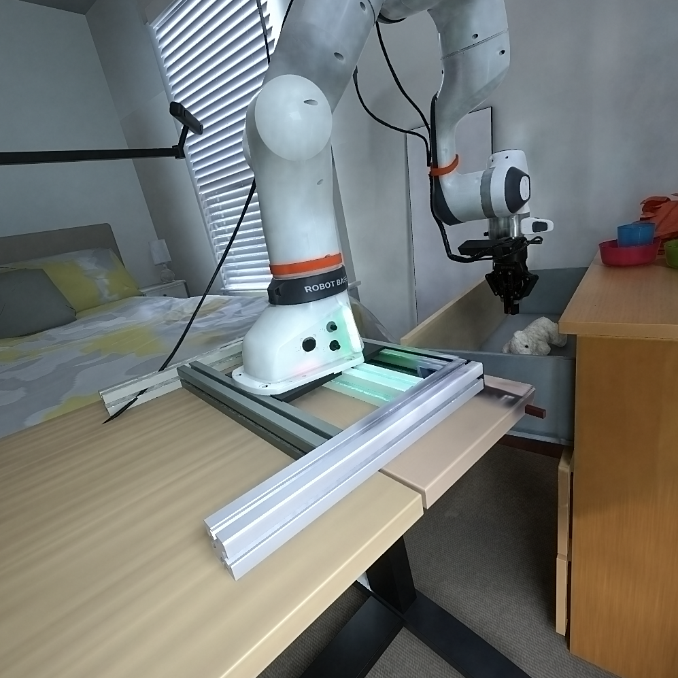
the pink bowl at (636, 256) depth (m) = 0.858
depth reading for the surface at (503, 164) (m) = 0.772
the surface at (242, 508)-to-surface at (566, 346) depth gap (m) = 0.754
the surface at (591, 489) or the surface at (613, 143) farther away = surface at (613, 143)
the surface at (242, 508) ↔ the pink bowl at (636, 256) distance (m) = 0.962
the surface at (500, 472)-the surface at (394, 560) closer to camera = surface at (394, 560)
